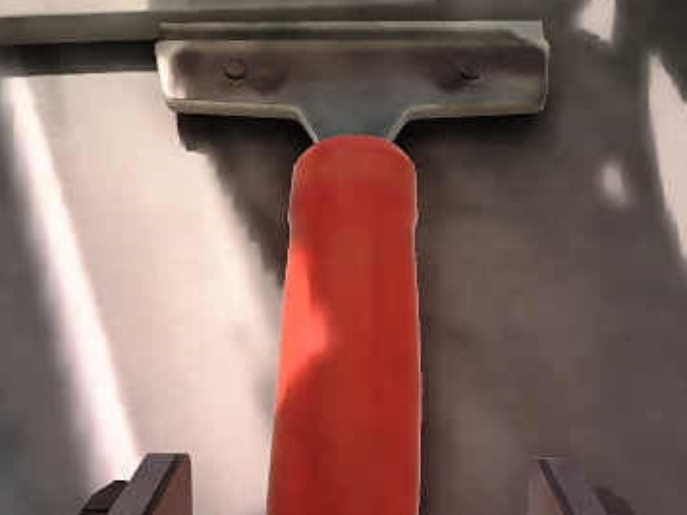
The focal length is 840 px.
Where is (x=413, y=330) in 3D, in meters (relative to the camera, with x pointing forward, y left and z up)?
(0.177, -0.015, -0.016)

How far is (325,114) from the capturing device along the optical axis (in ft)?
0.69

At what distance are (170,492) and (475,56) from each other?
0.14 m

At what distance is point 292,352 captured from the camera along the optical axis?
0.17 m

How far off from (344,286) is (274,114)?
2.43 inches

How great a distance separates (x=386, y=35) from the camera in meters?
0.22

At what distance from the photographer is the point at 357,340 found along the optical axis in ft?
0.56

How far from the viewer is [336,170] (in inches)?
7.45

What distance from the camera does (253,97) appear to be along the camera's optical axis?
214 mm

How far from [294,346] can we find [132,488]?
0.05 m

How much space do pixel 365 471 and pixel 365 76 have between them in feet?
0.34

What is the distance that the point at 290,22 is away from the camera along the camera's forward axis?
0.759 ft

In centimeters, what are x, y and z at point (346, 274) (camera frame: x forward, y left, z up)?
(17.7, -0.1, -0.4)

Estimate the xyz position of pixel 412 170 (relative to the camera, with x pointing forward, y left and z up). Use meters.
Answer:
(0.196, -0.016, 0.020)

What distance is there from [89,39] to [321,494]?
5.86 inches

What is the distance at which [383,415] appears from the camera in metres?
0.16

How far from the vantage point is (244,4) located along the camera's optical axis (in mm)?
228
